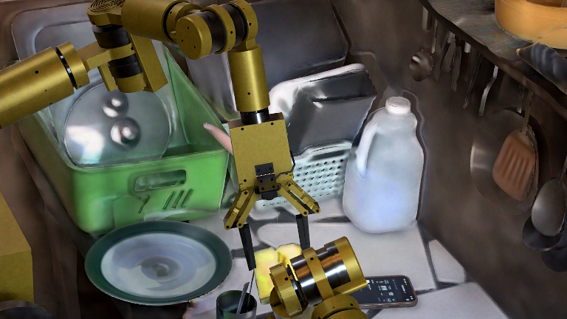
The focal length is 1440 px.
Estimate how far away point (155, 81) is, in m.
2.254
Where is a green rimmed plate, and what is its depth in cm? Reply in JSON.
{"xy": [160, 259], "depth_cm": 254.3}
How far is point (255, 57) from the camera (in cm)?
206.8
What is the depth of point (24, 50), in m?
2.814
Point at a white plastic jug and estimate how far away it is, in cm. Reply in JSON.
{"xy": [385, 159], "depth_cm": 257.3}
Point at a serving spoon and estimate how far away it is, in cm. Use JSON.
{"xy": [552, 190], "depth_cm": 212.5}
